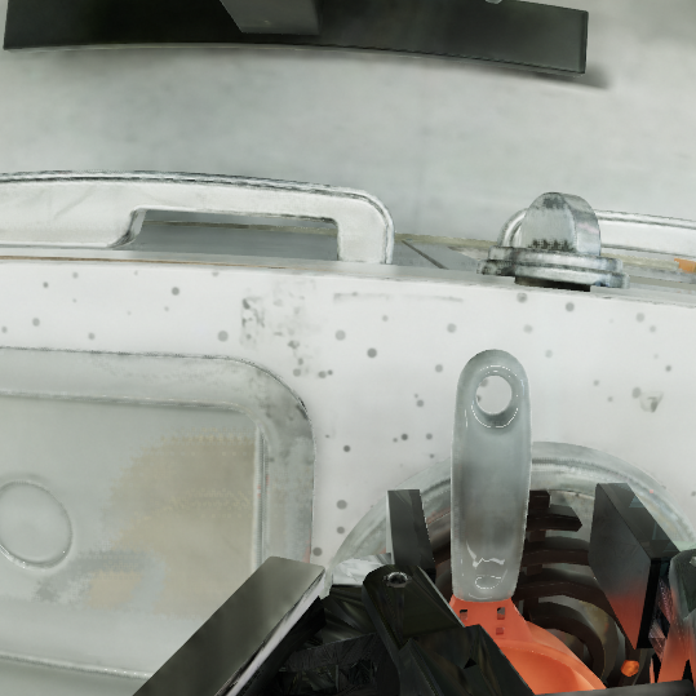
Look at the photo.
is pixel (128, 373) further away than 300 mm from cam
Write 1 for yes and 0 for no. 0
At what distance from the camera does the oven knob @ (575, 243) appear (millimetres)? Just the number. 244
Based on this photo, what's the distance between the orange pan @ (496, 462) and pixel (198, 598) (millimetres)? Just the number. 186
I want to know how far pixel (13, 447) is from the camera. I need it in millimetres. Just the number. 296
Quick check: how far is pixel (13, 447) from the oven knob @ (575, 243) (millimetres)? Just the number. 236
Q: distance between pixel (149, 205) and pixel (536, 60) (millimetres)? Just the number. 509
Given 600 mm, is pixel (191, 453) nearer the camera than that? Write 1 for yes and 0 for no. 1
How much farther than the orange pan @ (496, 462) is pixel (536, 60) from the camera (millimetres)? Just the number. 532
